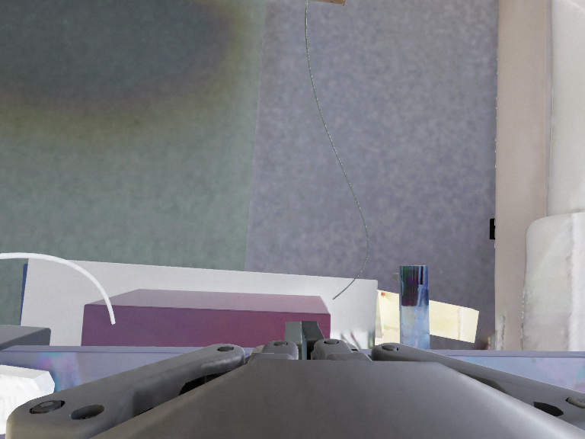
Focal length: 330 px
Q: How far is it from the spot at (174, 425) over to the spot at (81, 412)?
[A] 1.2 inches
[B] 2.4 inches
[C] 0.6 inches
[D] 4.8 inches
A: B
Q: Say the depth of the spot at (174, 425).
[A] 0.9 inches
[B] 0.5 inches
A: A
Q: What's the distance from my viewpoint to the spot at (335, 383)?
[A] 0.5 inches
[B] 0.9 inches
A: B
Q: Check the photo: how much farther is the spot at (196, 363) than the spot at (81, 412)?
[A] 0.2 inches
[B] 1.0 inches
[C] 0.5 inches
[D] 0.1 inches
A: B
Q: Along the viewing direction, how far away is the spot at (172, 382)?
[A] 3.4 inches
[B] 1.7 inches
A: A
Q: please estimate depth for the spot at (154, 369)
[A] 5.0 inches
[B] 1.7 inches
[C] 3.5 inches
[D] 2.4 inches
A: C
